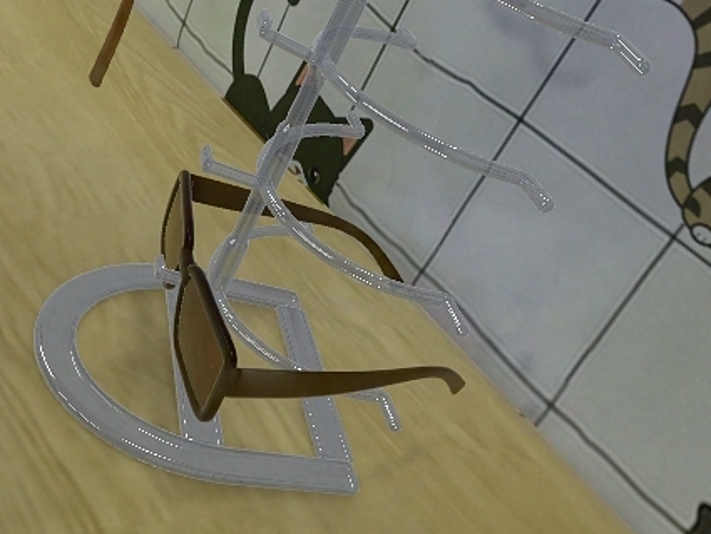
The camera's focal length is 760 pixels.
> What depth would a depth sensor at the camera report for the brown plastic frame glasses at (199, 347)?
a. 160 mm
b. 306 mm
b. 306 mm
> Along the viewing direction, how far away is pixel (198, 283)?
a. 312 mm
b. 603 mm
a. 312 mm
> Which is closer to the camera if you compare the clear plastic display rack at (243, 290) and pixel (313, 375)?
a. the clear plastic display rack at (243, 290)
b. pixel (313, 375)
b. pixel (313, 375)
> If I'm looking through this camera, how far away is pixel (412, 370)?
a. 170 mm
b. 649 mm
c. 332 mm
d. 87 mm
c. 332 mm
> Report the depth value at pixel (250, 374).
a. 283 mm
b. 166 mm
a. 283 mm
